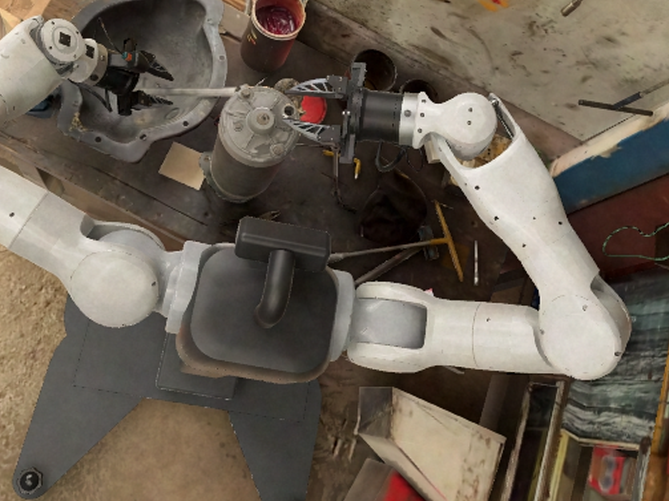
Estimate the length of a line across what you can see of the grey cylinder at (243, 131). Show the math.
Actual size ≈ 12.7 cm
Edge pixels: (219, 119), (288, 154)
Apparent size = √((288 - 219)² + (154 - 119)²) = 77 px
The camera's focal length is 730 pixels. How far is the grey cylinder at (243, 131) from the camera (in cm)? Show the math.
Distance from the camera = focal length × actual size / apparent size = 730 × 12.7 / 77 = 120.4 cm
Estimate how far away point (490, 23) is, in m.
1.347
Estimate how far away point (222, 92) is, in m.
1.388
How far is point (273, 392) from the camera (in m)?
2.125
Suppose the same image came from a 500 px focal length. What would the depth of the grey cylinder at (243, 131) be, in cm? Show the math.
Distance from the camera = focal length × actual size / apparent size = 500 × 12.7 / 77 = 82.5 cm
